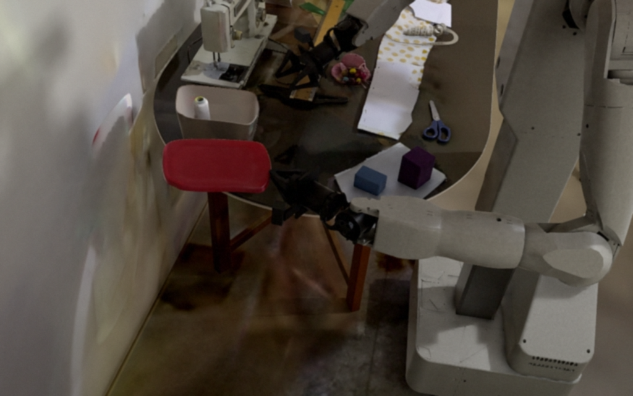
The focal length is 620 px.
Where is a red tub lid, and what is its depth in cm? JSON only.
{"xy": [209, 174], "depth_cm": 128.7}
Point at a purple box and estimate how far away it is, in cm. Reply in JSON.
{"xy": [417, 159], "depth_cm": 150.8}
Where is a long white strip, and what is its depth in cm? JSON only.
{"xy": [389, 90], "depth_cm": 187.3}
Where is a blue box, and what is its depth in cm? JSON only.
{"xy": [364, 176], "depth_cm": 151.5}
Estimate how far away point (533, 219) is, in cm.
161.6
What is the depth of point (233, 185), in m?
1.26
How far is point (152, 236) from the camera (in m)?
2.10
